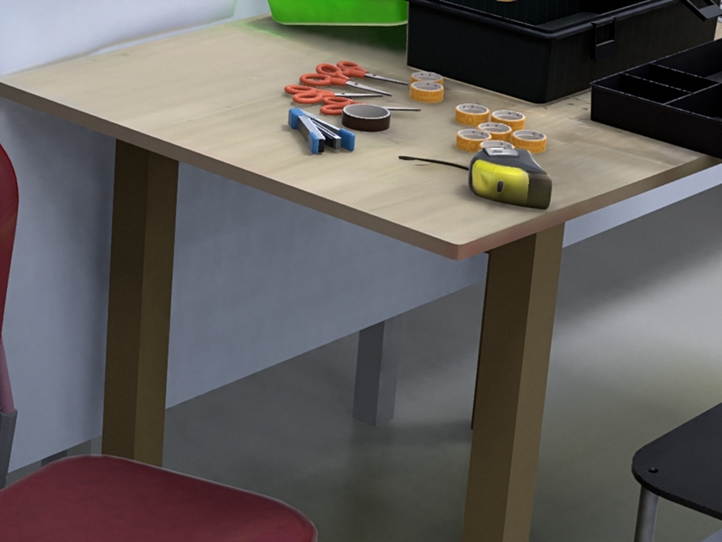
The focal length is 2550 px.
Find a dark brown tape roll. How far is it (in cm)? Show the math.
Position in the image: (371, 118)
Edge pixels: (341, 115), (390, 120)
Apparent size = √((390 - 341)² + (120 - 115)²) = 49 px
Real size ≈ 4.8 cm
Distance from the camera = focal length · real size / apparent size = 2550 · 4.8 / 49 = 249.8 cm
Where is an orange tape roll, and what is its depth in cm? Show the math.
Position in the image: (418, 88)
Edge pixels: (409, 92), (443, 92)
Apparent size = 443 - 409 = 34 px
Real size ≈ 3.5 cm
Distance from the camera = focal length · real size / apparent size = 2550 · 3.5 / 34 = 262.5 cm
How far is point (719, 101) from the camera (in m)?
2.640
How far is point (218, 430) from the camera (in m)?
3.376
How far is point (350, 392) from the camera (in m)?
3.526
